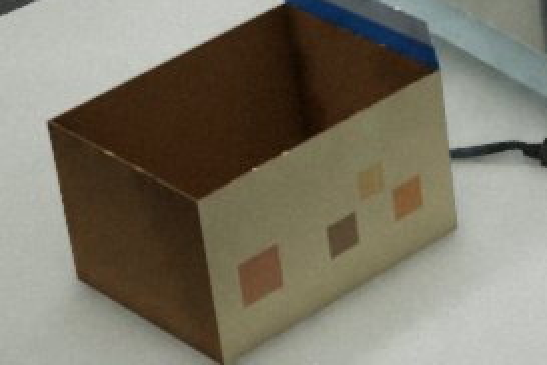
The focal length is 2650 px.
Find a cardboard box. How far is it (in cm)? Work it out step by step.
Location: (265, 225)
Edge pixels: (74, 266), (434, 50)
Span in pixels = sqrt((434 - 74)^2 + (266 - 50)^2) = 420 px
Physical span: about 35.6 cm
Depth = focal length * physical span / span in pixels = 2650 * 35.6 / 420 = 224.6 cm
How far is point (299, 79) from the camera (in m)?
2.37
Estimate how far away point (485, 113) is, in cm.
245.3
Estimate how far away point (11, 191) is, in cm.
240.0
